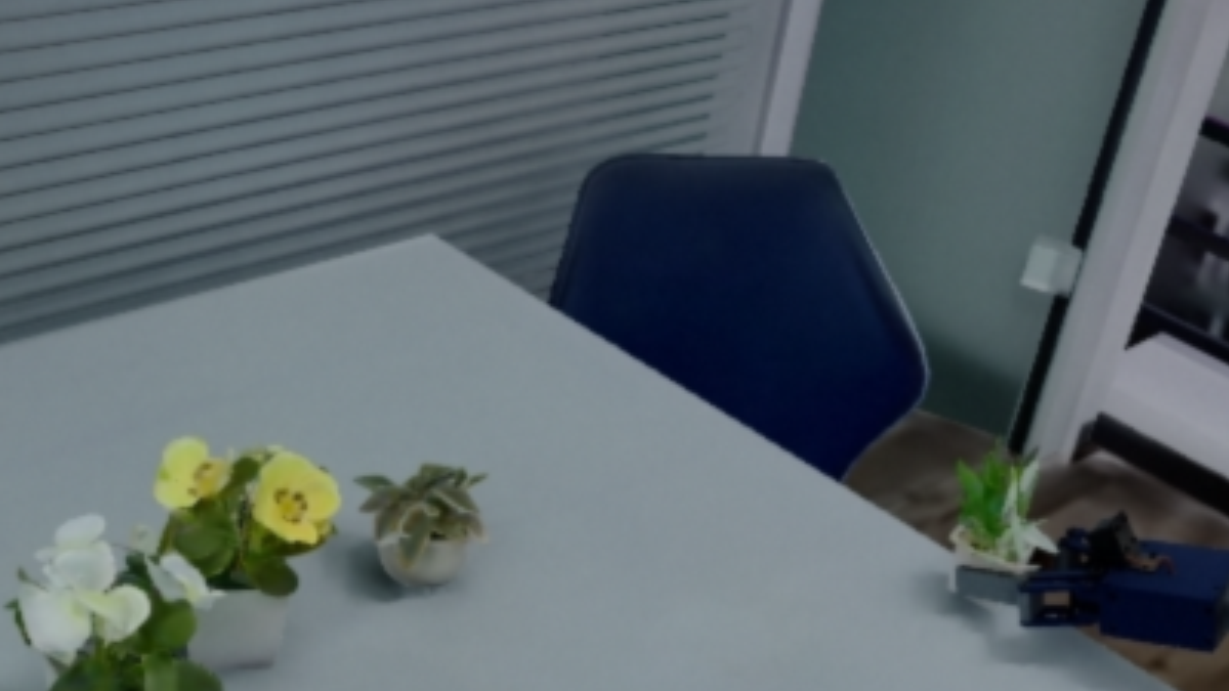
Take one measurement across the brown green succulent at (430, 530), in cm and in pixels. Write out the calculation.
Real size ≈ 8.4 cm
Opposite edges: (419, 467), (441, 585)
Size in pixels = √((441 − 419)² + (585 − 467)²) = 120 px
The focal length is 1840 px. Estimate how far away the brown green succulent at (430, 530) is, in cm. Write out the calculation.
Depth = focal length × real size / size in pixels = 1840 × 8.4 / 120 = 128.8 cm
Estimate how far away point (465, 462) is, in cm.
143.4
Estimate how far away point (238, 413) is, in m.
1.439
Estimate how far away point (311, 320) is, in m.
1.581
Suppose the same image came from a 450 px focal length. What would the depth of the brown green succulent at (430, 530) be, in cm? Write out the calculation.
Depth = focal length × real size / size in pixels = 450 × 8.4 / 120 = 31.5 cm
